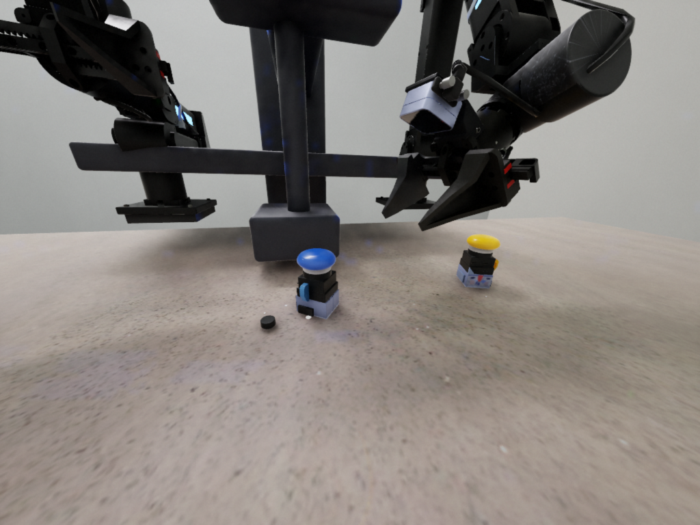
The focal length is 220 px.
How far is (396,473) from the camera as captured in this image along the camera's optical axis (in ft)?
0.40

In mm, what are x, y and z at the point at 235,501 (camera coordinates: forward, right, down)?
(109, -56, 117)

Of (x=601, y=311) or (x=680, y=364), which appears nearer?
(x=680, y=364)

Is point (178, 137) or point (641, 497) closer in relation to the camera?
point (641, 497)

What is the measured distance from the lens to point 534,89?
20.6 cm

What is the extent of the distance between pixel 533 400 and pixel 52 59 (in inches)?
19.94

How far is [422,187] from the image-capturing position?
11.85 inches

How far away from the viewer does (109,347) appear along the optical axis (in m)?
0.20

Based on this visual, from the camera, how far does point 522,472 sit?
12.3 cm

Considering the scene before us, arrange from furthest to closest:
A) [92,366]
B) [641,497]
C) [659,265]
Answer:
1. [659,265]
2. [92,366]
3. [641,497]

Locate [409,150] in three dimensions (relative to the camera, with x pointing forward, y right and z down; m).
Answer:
(0.451, 0.121, -0.227)

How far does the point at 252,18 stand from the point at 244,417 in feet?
1.33

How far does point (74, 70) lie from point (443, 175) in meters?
0.40

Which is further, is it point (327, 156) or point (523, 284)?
point (327, 156)

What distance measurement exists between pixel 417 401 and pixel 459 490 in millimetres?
48

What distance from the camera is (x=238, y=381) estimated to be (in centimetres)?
17.0

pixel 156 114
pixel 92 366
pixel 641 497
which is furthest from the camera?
pixel 156 114

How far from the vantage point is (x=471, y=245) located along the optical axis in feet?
1.01

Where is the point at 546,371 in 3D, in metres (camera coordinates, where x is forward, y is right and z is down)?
(0.186, 0.164, 0.091)

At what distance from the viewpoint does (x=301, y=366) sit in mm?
185

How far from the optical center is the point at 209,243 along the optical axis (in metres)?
0.47

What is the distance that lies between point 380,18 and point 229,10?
0.17 metres

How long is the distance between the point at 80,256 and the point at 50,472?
422mm
